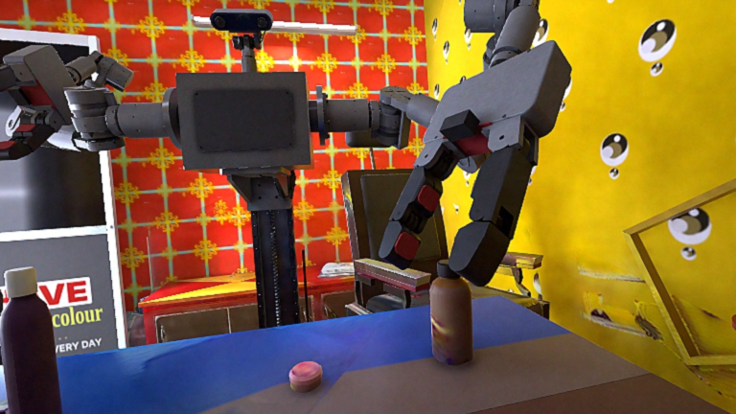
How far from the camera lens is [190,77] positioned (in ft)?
2.539

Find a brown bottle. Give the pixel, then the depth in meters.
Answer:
(449,330), 0.363 meters

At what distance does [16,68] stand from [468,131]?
1004mm

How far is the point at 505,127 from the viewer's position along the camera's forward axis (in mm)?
347

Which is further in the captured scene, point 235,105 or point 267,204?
point 267,204

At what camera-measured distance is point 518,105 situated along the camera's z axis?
1.137 ft

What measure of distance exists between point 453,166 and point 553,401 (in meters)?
0.293

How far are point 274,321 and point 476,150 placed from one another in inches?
38.44

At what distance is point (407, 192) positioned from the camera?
433 mm

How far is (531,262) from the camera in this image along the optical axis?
105.9 centimetres

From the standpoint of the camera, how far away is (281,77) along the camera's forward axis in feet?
2.624

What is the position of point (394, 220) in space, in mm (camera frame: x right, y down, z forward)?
(36, 19, 428)

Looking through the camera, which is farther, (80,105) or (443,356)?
(80,105)

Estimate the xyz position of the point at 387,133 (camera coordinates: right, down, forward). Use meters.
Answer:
(0.058, -0.218, 0.924)

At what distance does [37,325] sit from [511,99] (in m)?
0.519

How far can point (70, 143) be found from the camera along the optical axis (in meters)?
0.866

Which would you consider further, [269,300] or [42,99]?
[269,300]

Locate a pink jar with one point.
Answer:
[311, 375]

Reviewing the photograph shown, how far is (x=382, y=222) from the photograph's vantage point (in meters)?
1.313
